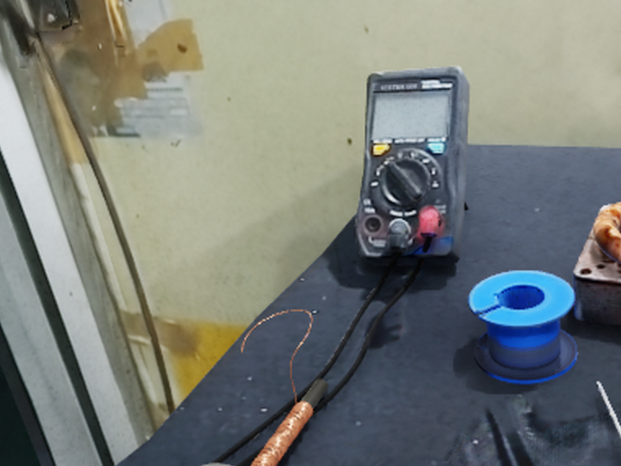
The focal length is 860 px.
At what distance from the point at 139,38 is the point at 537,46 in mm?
360

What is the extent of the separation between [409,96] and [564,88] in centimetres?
17.4

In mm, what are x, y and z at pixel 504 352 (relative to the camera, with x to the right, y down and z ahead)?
(95, 59, 428)

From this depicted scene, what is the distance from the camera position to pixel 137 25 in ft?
2.586

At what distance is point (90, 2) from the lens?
799mm

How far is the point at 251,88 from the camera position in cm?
76.9

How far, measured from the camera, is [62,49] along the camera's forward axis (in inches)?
33.12

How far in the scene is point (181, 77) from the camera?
79.6 cm

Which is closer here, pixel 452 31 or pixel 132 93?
pixel 452 31

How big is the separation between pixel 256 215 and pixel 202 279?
0.386 feet

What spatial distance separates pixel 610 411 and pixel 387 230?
17.8cm

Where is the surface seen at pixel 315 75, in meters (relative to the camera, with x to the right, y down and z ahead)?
(0.004, -0.133, 0.735)

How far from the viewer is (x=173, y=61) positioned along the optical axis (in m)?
0.791

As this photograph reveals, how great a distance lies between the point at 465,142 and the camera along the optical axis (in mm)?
531

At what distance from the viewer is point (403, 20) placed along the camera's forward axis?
67.8cm

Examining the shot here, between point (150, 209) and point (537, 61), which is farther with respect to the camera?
point (150, 209)
